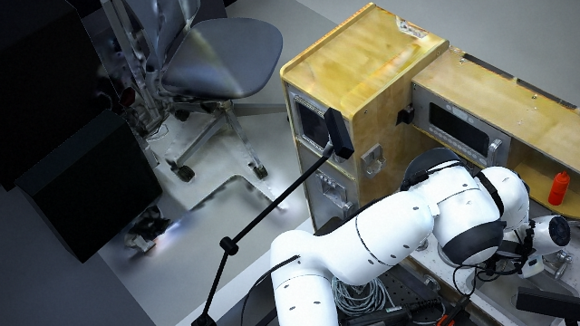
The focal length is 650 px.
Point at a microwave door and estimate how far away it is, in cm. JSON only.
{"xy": [451, 132], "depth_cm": 176.7}
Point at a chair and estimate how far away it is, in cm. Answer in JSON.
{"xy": [253, 57], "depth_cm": 261.6}
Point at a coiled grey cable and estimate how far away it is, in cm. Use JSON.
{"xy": [334, 285], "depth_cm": 161.1}
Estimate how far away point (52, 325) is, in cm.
255.1
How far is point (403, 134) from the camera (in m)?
1.87
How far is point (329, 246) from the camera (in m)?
1.16
